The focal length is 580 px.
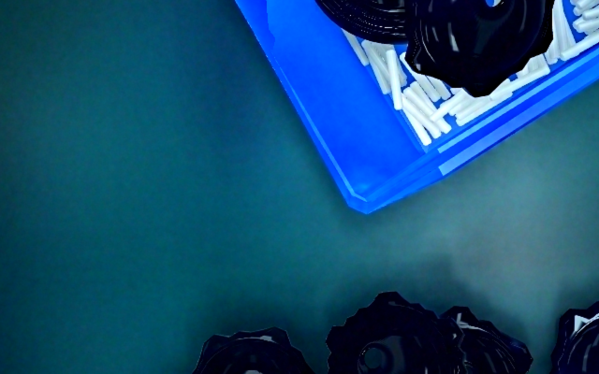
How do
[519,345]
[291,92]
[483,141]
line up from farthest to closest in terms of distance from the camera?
[519,345] > [291,92] > [483,141]

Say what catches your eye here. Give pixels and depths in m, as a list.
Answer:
- white pin (584, 46): 0.174 m

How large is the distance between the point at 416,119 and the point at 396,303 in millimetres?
60

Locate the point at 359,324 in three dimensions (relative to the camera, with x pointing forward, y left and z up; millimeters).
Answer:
(189, -20, -45)

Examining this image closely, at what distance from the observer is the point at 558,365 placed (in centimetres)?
18.2

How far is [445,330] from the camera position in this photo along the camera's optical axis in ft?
0.588

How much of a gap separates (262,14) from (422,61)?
4.8cm

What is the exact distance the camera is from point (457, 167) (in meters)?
0.130

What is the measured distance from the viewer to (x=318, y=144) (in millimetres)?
159

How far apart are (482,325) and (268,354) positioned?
0.230ft

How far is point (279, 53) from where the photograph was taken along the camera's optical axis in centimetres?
16.4

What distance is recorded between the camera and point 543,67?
17.6 cm

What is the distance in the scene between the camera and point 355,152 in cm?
16.7

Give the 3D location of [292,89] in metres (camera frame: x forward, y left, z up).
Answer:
(0.161, 0.002, 0.027)

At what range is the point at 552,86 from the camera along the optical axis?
12.4 cm

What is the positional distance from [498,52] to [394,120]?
38 millimetres

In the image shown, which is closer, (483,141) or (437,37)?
(483,141)

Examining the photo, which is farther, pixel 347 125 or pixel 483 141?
pixel 347 125
